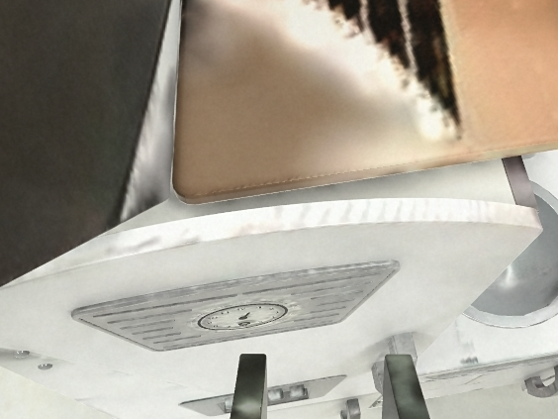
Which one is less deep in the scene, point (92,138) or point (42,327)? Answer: point (92,138)
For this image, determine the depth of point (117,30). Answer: 0.246 m
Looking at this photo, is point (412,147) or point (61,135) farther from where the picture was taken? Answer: point (412,147)
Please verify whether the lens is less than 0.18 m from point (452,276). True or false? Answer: false
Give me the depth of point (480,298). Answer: 0.710 m
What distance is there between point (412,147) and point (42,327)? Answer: 0.173 m
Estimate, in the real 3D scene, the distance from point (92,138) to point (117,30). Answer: 0.050 m
